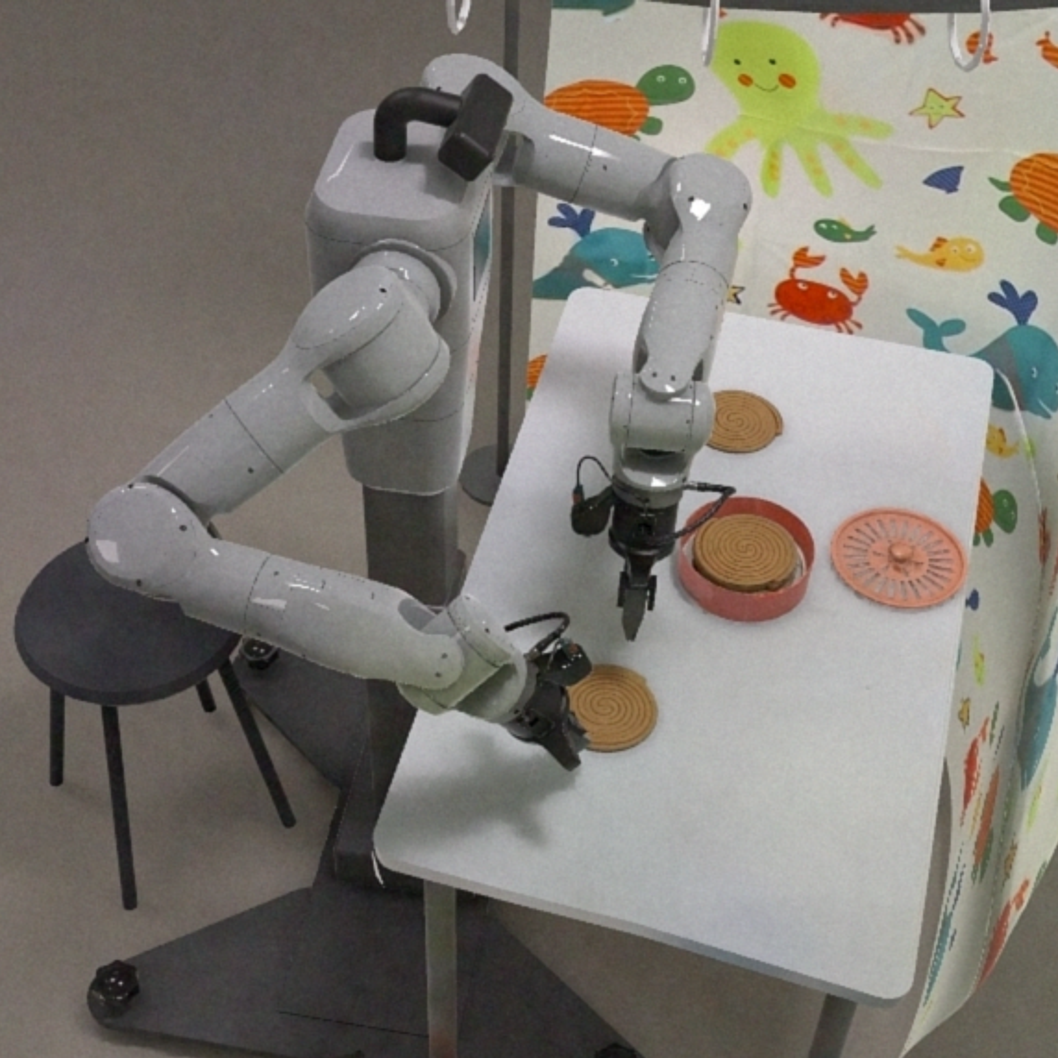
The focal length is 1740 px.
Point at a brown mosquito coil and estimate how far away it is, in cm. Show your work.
Pixel: (727, 555)
Endpoints: (692, 551), (796, 551)
Span in the image = 796 − 692 = 104 px
Physical span ≈ 12.3 cm
Depth = focal length × physical span ÷ span in the image = 1740 × 12.3 ÷ 104 = 205.8 cm
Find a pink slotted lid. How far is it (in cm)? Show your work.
Pixel: (903, 561)
Endpoints: (832, 535), (965, 580)
Span in the image = √((965 − 832)² + (580 − 535)²) = 140 px
Physical span ≈ 16.3 cm
Depth = focal length × physical span ÷ span in the image = 1740 × 16.3 ÷ 140 = 202.6 cm
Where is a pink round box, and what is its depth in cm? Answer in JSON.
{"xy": [737, 505], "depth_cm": 208.7}
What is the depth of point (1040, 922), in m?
2.589
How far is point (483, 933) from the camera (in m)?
2.508
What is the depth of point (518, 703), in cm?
167.4
